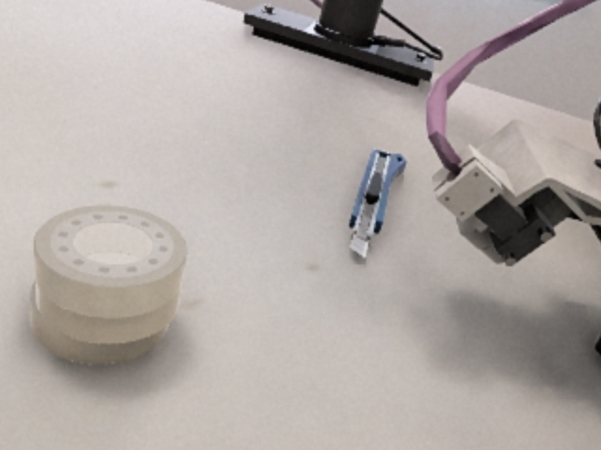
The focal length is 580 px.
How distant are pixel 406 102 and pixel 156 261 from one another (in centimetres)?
41.9

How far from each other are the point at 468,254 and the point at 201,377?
186 mm

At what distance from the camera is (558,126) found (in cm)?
62.7

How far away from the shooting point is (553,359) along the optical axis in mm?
263

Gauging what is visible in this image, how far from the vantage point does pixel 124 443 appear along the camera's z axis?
0.582ft

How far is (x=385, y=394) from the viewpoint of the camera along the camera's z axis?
8.64 inches

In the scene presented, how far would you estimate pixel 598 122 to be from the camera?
0.218 meters

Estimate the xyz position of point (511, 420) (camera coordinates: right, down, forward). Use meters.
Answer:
(0.084, 0.078, 0.222)

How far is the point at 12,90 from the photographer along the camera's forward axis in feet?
1.220

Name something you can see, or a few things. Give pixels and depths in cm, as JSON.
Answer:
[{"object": "blue utility knife", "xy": [372, 205], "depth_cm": 34.2}, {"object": "off-white cylinder", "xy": [89, 351], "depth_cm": 19.7}]

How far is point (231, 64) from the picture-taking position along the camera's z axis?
1.730ft

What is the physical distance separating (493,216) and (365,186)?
0.141m

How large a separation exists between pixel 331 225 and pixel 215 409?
14.8cm

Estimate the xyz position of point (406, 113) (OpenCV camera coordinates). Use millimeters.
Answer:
(99, -103, 532)

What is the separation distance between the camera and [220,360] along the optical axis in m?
0.216
